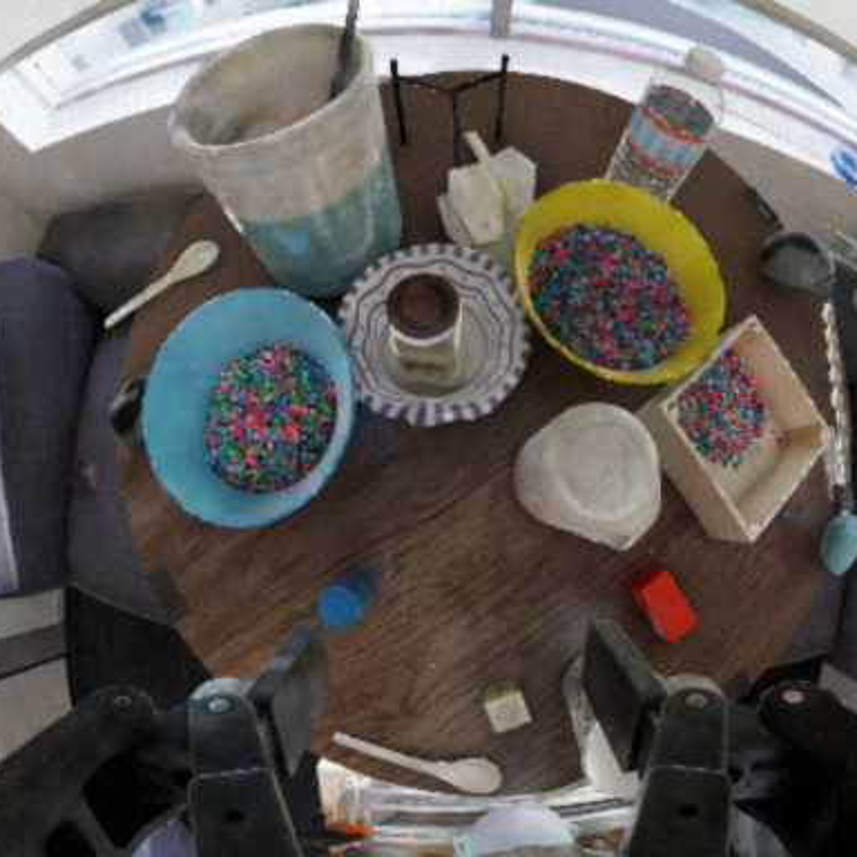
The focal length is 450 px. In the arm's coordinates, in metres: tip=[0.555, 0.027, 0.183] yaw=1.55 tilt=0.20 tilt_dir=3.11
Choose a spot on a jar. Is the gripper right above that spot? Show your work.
Jar: at (429, 364)
Where the gripper would land: (453, 548)
Error right in the picture ≈ -0.018 m
Error up in the picture ≈ 0.128 m
Picture right, in the arm's axes = (cos(yaw), sin(yaw)) = (cos(1.55), sin(1.55)) = (0.021, 1.000)
Picture up, in the arm's axes = (-sin(yaw), cos(yaw)) = (-1.000, 0.021)
Move = error right × picture right + error up × picture up = -0.018 × (0.021, 1.000) + 0.128 × (-1.000, 0.021) = (-0.128, -0.015) m
Target = tip + move = (0.555, 0.027) + (-0.128, -0.015) = (0.427, 0.012) m
Distance to move = √((-0.128)² + (-0.015)²) = 0.129 m
Lined up (within 0.02 m)? 0.129 ≥ 0.02, so no
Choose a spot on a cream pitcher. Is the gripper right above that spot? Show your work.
Cream pitcher: at (570, 469)
Where the gripper would land: (453, 548)
Error right in the picture ≈ 0.065 m
Error up in the picture ≈ 0.055 m
Picture right, in the arm's axes = (cos(yaw), sin(yaw)) = (cos(1.55), sin(1.55)) = (0.021, 1.000)
Picture up, in the arm's axes = (-sin(yaw), cos(yaw)) = (-1.000, 0.021)
Move = error right × picture right + error up × picture up = 0.065 × (0.021, 1.000) + 0.055 × (-1.000, 0.021) = (-0.054, 0.066) m
Target = tip + move = (0.555, 0.027) + (-0.054, 0.066) = (0.501, 0.093) m
Distance to move = √((-0.054)² + 0.066²) = 0.085 m
Lined up (within 0.02 m)? 0.085 ≥ 0.02, so no
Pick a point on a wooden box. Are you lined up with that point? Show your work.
Wooden box: at (750, 458)
Where the gripper would land: (453, 548)
Error right in the picture ≈ 0.269 m
Error up in the picture ≈ 0.067 m
Picture right, in the arm's axes = (cos(yaw), sin(yaw)) = (cos(1.55), sin(1.55)) = (0.021, 1.000)
Picture up, in the arm's axes = (-sin(yaw), cos(yaw)) = (-1.000, 0.021)
Move = error right × picture right + error up × picture up = 0.269 × (0.021, 1.000) + 0.067 × (-1.000, 0.021) = (-0.061, 0.270) m
Target = tip + move = (0.555, 0.027) + (-0.061, 0.270) = (0.494, 0.297) m
Distance to move = √((-0.061)² + 0.270²) = 0.277 m
Lined up (within 0.02 m)? 0.277 ≥ 0.02, so no
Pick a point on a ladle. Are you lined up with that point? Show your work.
Ladle: at (806, 262)
Where the gripper would land: (453, 548)
Error right in the picture ≈ 0.333 m
Error up in the picture ≈ 0.244 m
Picture right, in the arm's axes = (cos(yaw), sin(yaw)) = (cos(1.55), sin(1.55)) = (0.021, 1.000)
Picture up, in the arm's axes = (-sin(yaw), cos(yaw)) = (-1.000, 0.021)
Move = error right × picture right + error up × picture up = 0.333 × (0.021, 1.000) + 0.244 × (-1.000, 0.021) = (-0.237, 0.338) m
Target = tip + move = (0.555, 0.027) + (-0.237, 0.338) = (0.318, 0.365) m
Distance to move = √((-0.237)² + 0.338²) = 0.413 m
Lined up (within 0.02 m)? 0.413 ≥ 0.02, so no
